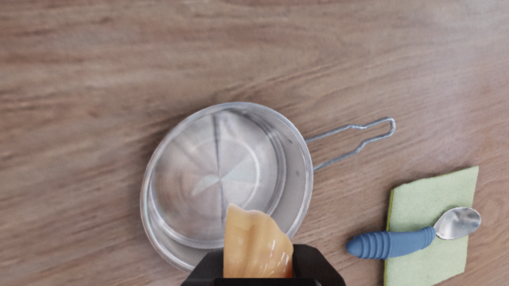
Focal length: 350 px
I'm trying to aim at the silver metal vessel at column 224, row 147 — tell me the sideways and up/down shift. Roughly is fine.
Approximately 2 cm to the left and 4 cm up.
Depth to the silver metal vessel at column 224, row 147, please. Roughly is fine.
That's 21 cm.
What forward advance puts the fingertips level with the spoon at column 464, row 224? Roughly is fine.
Something like 15 cm.
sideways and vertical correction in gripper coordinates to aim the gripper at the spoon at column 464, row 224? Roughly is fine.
The in-plane displacement from the gripper axis to the spoon at column 464, row 224 amounts to 19 cm to the right and 6 cm down.
